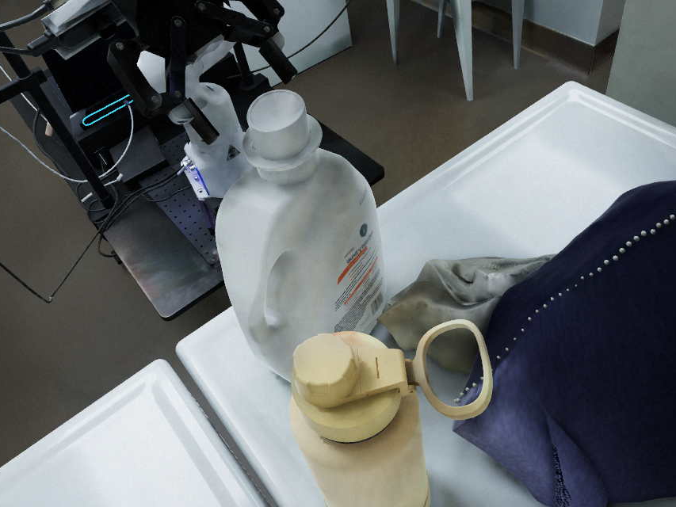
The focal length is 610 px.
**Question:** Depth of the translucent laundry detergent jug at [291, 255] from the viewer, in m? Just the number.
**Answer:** 0.54

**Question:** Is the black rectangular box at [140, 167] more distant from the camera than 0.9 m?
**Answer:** Yes

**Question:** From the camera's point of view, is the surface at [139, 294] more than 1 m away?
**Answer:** Yes

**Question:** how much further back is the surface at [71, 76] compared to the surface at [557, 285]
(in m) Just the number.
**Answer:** 0.85

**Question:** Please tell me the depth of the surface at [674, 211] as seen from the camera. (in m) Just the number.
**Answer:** 0.54

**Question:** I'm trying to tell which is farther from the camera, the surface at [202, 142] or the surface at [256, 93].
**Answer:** surface at [256, 93]

